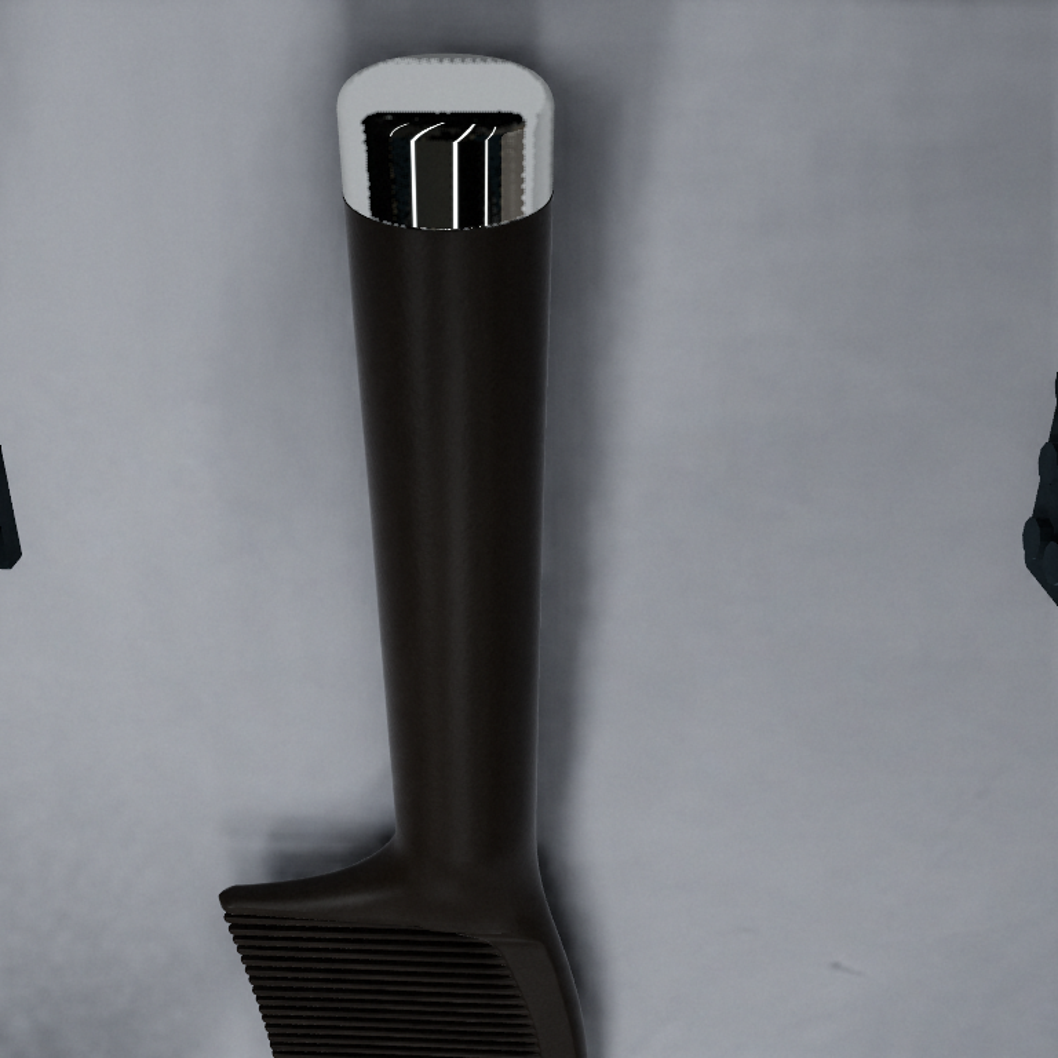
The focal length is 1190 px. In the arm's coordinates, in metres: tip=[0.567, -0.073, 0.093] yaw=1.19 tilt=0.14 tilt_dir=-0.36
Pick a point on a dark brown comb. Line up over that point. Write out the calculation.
Dark brown comb: at (463, 496)
Where the gripper would land: (520, 339)
Gap right in the image ~ -0.005 m
Gap up in the image ~ -0.016 m
Image right, in the arm's axes = (cos(yaw), sin(yaw)) = (cos(1.19), sin(1.19)) = (0.372, 0.928)
Image up, in the arm's axes = (-sin(yaw), cos(yaw)) = (-0.928, 0.372)
Move = gap right * image right + gap up * image up = -0.005 * (0.372, 0.928) + (-0.016) * (-0.928, 0.372) = (0.013, -0.011) m
Target = tip + move = (0.567, -0.073) + (0.013, -0.011) = (0.580, -0.084) m
Distance to move = sqrt(0.013**2 + (-0.011)**2) = 0.017 m
Lined up before moving (within 0.02 m)? 0.017 < 0.02, so yes
